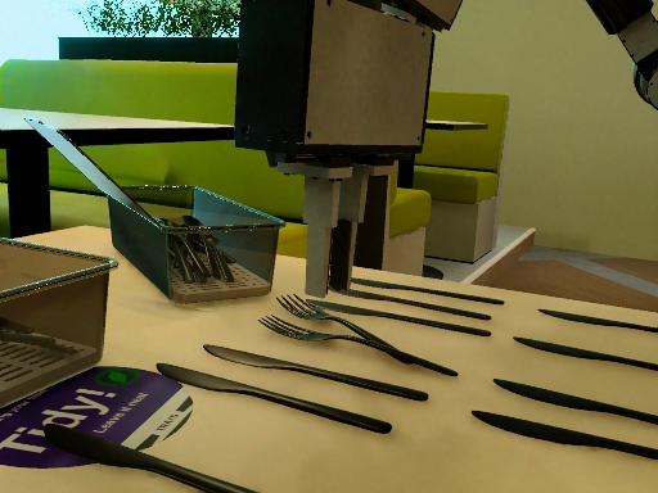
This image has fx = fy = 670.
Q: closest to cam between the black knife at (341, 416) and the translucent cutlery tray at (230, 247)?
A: Of the black knife at (341, 416) and the translucent cutlery tray at (230, 247), nearest the camera position is the black knife.
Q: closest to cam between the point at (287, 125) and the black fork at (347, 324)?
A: Of the point at (287, 125) and the black fork at (347, 324), nearest the camera position is the point at (287, 125).
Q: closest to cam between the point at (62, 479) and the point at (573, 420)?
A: Of the point at (62, 479) and the point at (573, 420), nearest the camera position is the point at (62, 479).
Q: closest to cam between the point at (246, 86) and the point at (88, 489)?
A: Of the point at (246, 86) and the point at (88, 489), nearest the camera position is the point at (88, 489).
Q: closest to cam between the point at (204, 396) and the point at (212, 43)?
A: Of the point at (204, 396) and the point at (212, 43), nearest the camera position is the point at (204, 396).
